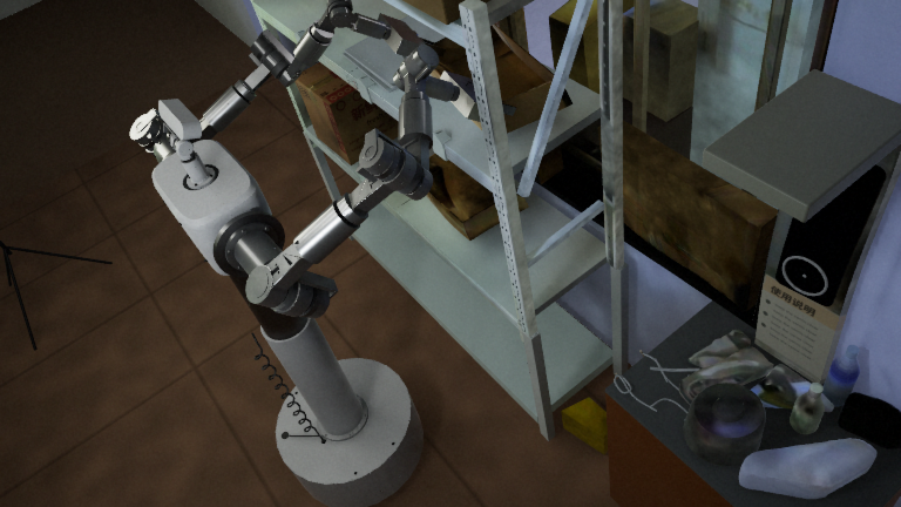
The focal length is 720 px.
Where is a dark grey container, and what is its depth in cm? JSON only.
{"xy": [710, 424], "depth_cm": 175.2}
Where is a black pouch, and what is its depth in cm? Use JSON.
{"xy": [859, 406], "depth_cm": 176.6}
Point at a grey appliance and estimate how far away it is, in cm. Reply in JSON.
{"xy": [832, 157], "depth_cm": 124.3}
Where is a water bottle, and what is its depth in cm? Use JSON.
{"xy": [835, 385], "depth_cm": 179.4}
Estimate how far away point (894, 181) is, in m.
1.389
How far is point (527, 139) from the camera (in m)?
1.866
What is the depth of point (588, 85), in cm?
233.6
